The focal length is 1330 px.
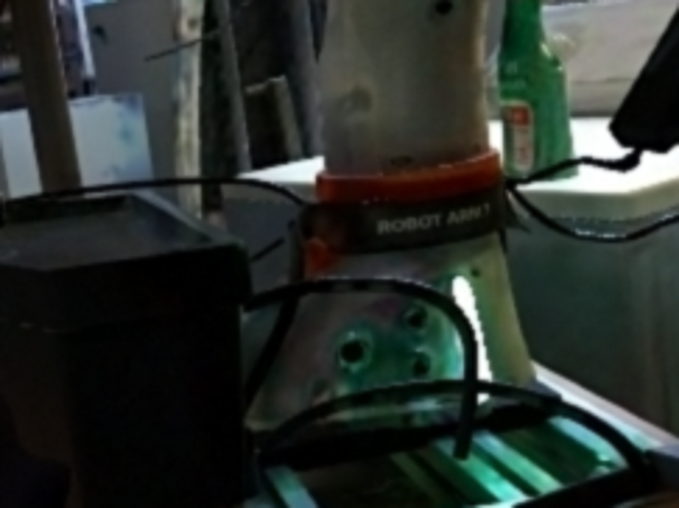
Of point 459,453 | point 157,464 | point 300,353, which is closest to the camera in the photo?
point 459,453

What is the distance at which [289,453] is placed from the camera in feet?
2.645

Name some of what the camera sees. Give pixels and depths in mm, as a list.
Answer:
- black cable (565, 408): 693 mm

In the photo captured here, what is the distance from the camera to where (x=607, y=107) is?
6.389 ft

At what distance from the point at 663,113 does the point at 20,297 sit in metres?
0.407

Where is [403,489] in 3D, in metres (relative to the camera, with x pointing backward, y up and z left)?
(-0.859, -0.152, -0.041)

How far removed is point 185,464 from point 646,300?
28.37 inches

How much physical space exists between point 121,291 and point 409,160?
0.229 m

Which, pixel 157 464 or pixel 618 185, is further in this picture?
pixel 618 185

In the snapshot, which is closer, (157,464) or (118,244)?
(157,464)

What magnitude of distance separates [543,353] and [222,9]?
3.309 ft

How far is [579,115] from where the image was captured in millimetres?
1988

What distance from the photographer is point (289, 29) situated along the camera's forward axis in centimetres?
237.9

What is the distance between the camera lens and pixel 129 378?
0.711 meters

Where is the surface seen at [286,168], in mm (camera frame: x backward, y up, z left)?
(-1881, 120, 75)

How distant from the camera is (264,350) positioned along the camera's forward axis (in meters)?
0.808

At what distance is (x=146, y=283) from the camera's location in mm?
694

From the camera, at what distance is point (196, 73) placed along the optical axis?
7.327 ft
